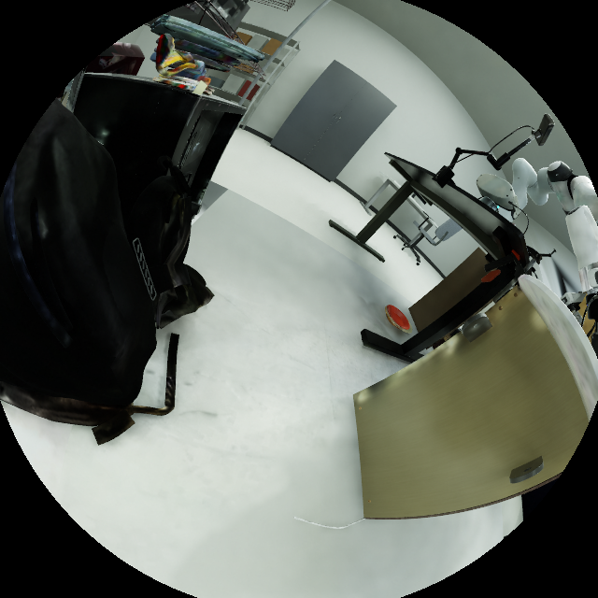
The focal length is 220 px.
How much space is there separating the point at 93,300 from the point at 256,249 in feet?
2.439

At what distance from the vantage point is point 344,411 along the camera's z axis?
56.5 centimetres

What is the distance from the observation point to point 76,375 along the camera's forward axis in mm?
124

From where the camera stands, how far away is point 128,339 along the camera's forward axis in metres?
0.157

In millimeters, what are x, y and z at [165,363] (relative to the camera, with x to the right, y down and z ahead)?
(-277, 135, 380)

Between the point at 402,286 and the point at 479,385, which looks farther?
the point at 402,286

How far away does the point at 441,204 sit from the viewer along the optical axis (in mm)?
972

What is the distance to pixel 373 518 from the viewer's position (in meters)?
0.326

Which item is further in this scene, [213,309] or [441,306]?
[441,306]

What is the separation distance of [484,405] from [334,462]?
37.7 cm

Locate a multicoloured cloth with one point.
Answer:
(192, 77)

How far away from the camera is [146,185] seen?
0.276 metres

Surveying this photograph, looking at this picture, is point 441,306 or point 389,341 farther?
point 441,306

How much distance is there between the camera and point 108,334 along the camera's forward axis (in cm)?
12.0

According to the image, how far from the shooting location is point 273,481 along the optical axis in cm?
33.8

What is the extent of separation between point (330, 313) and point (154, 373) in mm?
639

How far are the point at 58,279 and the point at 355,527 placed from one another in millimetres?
701

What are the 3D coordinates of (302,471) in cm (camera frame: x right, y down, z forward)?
(0.7, 39.0, 38.4)
